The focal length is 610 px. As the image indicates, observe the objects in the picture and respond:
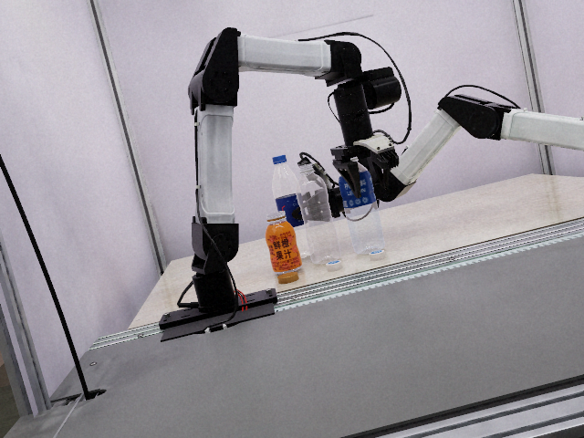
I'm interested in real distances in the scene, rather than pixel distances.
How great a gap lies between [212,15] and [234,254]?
981mm

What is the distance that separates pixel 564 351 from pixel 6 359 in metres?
0.630

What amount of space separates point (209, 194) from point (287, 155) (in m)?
0.826

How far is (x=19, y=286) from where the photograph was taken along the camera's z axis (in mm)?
791

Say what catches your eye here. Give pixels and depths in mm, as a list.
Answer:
- orange bottle (277, 231): 1218 mm
- clear bottle (323, 227): 1227 mm

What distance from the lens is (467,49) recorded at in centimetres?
182.7

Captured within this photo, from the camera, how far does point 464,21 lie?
1.817 m

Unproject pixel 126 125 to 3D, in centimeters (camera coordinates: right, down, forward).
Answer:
(-46.7, -26.4, 173.2)

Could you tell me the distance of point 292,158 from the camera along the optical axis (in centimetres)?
181.3

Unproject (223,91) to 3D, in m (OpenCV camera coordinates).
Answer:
(-0.112, -0.206, 0.994)

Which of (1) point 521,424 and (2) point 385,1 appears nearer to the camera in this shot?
(1) point 521,424

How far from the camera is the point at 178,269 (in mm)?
1587

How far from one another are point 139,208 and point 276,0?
71.3 centimetres

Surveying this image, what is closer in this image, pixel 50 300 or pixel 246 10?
pixel 50 300

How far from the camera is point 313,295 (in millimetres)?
1028

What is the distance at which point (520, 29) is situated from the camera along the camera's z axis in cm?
180.3

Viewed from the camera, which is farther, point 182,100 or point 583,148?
point 182,100

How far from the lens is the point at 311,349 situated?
755 millimetres
